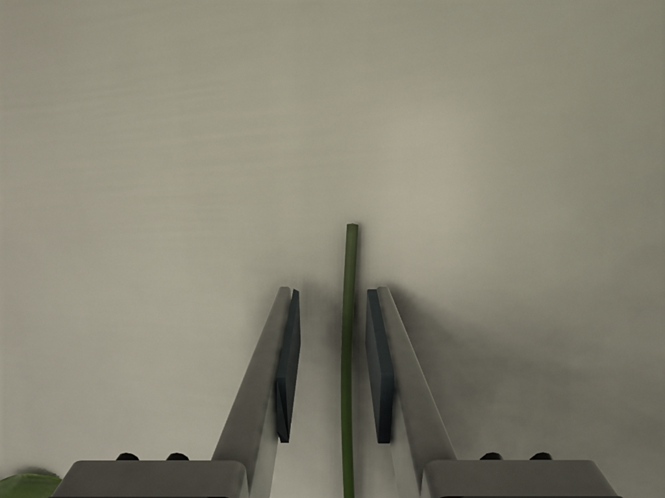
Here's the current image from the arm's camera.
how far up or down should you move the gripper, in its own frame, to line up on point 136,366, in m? 0.043 m down
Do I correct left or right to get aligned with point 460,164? Right
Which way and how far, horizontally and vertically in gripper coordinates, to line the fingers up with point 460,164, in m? 0.040 m right, then 0.049 m up
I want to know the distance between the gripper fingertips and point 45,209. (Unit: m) 0.142 m
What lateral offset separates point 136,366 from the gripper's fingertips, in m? 0.086 m left
